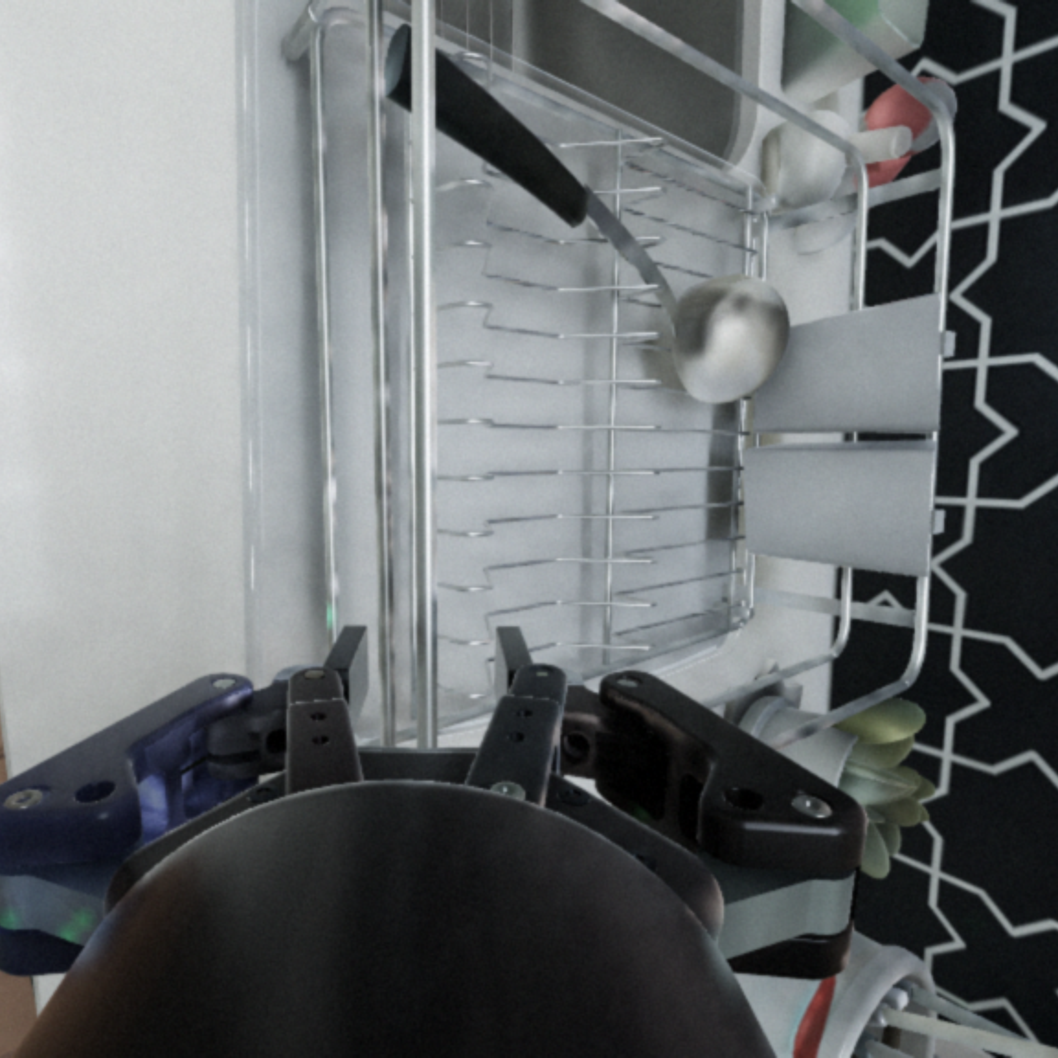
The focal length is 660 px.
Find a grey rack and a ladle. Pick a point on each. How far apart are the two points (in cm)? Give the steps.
Grey rack: pixel (814, 513), depth ≈ 41.4 cm
Ladle: pixel (728, 342), depth ≈ 38.0 cm
Difference in the image plane ≈ 12.0 cm
Depth difference = 41.4 − 38.0 = 3.4 cm
Straight-line distance = √(difference in the image plane² + depth difference²) = √(12.0² + 3.4²) = 12.5 cm
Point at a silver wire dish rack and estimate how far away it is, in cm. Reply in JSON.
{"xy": [425, 575], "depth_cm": 19.3}
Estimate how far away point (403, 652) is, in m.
0.342
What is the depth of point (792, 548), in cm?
42.5
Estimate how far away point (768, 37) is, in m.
0.478
